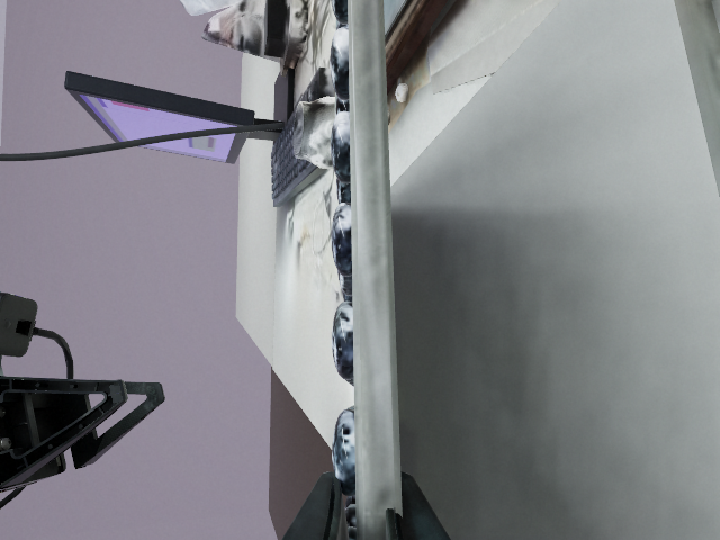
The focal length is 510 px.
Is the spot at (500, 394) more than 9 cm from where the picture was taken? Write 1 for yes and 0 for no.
1

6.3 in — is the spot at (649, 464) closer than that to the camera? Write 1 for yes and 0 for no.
1

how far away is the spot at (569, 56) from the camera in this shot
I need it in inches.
about 5.6 in

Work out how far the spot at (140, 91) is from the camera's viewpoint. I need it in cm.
about 72.9 cm

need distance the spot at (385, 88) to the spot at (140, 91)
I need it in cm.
about 74.6 cm

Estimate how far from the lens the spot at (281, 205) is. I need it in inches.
about 40.9 in

